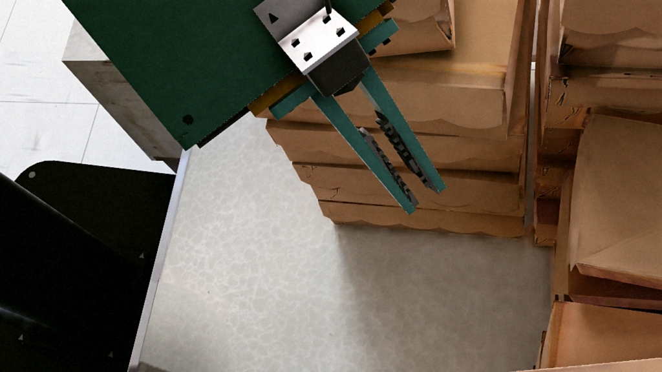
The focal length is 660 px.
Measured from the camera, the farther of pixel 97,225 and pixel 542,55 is pixel 97,225.
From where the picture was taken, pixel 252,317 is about 0.706 m away.
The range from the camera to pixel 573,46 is 0.407 m.
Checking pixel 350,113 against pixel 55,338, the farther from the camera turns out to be pixel 55,338.
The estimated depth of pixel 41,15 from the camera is 1.878 m.
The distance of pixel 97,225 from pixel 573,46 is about 0.911 m.
